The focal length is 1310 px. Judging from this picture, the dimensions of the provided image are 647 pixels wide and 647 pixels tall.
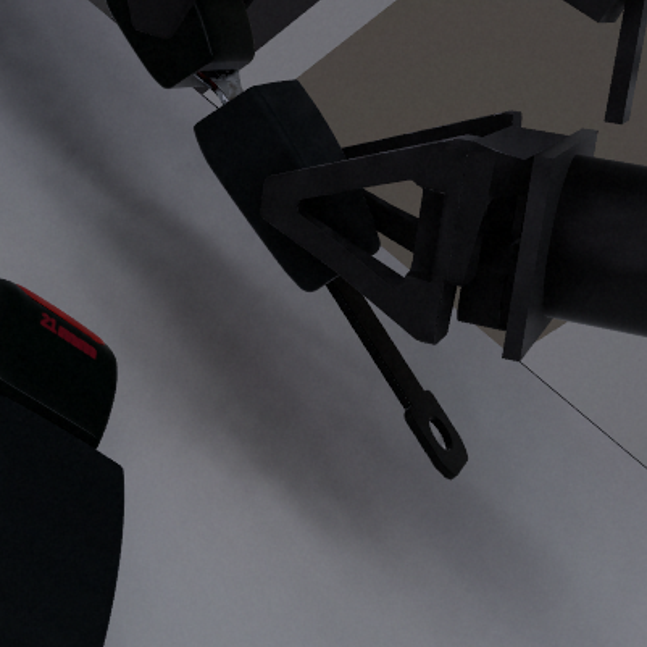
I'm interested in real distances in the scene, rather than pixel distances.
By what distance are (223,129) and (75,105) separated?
11.5 cm

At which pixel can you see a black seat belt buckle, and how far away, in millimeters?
(283, 118), 456 millimeters

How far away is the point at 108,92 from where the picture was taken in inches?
22.72

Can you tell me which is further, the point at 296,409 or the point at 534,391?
the point at 534,391

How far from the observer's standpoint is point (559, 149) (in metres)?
0.418

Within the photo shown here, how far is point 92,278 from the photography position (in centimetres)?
48.5

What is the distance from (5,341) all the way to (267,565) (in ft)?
0.479

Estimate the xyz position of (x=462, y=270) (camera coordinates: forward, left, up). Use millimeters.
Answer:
(415, -44, 17)

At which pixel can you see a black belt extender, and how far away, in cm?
[213, 16], 46.3 cm

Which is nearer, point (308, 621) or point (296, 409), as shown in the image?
point (308, 621)

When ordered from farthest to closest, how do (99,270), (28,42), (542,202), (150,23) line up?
(28,42)
(99,270)
(150,23)
(542,202)

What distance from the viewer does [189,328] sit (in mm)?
522

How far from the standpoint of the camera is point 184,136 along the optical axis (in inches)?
24.22

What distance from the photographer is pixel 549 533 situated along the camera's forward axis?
2.326 ft

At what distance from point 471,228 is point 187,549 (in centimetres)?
14.3

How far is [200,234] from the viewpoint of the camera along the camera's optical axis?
22.57 inches

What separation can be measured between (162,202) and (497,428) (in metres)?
0.264

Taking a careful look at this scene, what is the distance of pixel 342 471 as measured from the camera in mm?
559

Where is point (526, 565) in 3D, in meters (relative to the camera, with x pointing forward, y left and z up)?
(0.661, -0.102, -0.121)
